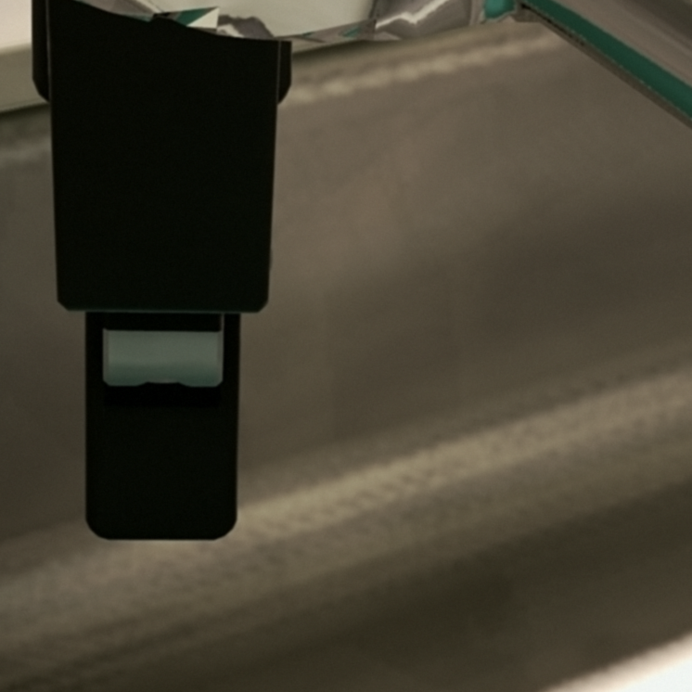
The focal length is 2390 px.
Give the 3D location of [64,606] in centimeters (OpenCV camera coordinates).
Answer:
(-6.4, 5.9, 54.5)

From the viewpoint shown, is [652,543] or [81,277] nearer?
[81,277]

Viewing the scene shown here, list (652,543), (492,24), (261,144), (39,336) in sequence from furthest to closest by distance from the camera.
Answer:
(652,543)
(492,24)
(39,336)
(261,144)

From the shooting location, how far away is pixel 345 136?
1.765 feet

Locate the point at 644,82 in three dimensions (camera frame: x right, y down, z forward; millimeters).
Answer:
(19, -17, 153)

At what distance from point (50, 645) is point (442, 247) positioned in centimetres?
13.0

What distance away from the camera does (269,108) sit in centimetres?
28.5

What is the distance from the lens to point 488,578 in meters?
0.57

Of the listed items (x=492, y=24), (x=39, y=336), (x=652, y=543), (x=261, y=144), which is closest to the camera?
(x=261, y=144)

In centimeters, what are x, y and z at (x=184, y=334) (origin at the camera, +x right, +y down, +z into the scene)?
(-2.2, -0.2, 32.0)

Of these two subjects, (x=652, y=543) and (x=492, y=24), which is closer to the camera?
(x=492, y=24)

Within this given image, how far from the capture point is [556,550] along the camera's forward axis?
58.5cm

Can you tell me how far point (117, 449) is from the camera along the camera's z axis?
0.34 meters

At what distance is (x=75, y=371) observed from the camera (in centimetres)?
52.7

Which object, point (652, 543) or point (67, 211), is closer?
point (67, 211)

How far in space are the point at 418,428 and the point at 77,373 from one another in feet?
0.32

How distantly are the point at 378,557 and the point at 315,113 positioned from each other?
0.11 meters

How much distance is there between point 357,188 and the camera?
54.6 cm

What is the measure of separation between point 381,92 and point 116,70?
262mm

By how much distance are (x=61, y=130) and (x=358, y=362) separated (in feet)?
0.94

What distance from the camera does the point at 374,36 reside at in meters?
0.15

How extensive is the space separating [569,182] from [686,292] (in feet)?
0.18

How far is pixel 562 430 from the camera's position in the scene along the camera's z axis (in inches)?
23.91
